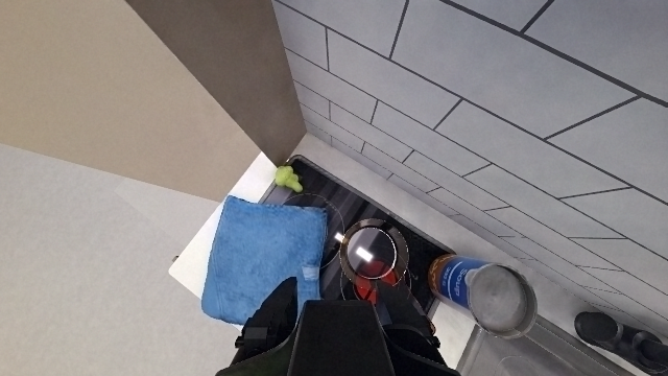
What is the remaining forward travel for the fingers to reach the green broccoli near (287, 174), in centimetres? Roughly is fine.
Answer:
14 centimetres forward.
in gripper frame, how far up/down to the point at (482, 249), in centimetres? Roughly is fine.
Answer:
The up/down move of the end effector in its own frame that lines it up with the point at (482, 249) is 2 centimetres down.
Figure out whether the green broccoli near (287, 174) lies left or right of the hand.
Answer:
Left, no doubt.
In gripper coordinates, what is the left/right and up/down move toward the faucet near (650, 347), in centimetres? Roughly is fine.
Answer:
The sideways and vertical offset from the gripper's axis to the faucet near (650, 347) is 31 centimetres to the right and 9 centimetres down.
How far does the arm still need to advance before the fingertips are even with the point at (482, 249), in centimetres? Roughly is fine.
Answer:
I'd say 13 centimetres.
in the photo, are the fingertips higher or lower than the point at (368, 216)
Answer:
In the photo, the fingertips appear lower than the point at (368, 216).
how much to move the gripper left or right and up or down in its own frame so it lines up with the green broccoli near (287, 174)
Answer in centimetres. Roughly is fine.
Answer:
You'd move 7 centimetres to the left and 8 centimetres up.
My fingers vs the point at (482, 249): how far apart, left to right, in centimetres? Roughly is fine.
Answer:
About 20 centimetres to the right.
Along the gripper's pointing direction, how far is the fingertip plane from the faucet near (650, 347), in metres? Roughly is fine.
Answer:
Roughly 0.05 metres ahead of the tips.
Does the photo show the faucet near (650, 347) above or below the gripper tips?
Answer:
In the photo, the faucet near (650, 347) is below the gripper tips.
